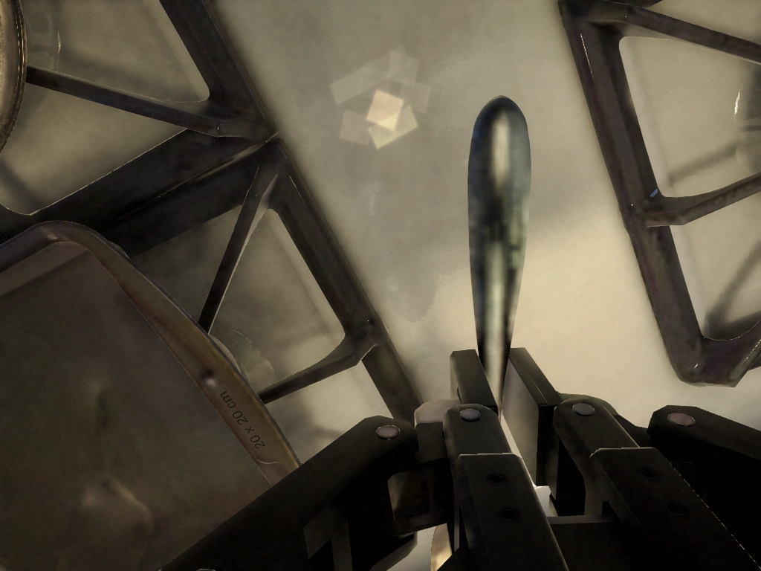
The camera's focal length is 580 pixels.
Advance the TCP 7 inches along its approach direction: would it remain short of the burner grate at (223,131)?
no
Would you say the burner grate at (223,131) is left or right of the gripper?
left
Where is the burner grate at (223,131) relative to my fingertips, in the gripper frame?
left by 3.9 inches, up by 2.7 inches, forward by 4.1 inches
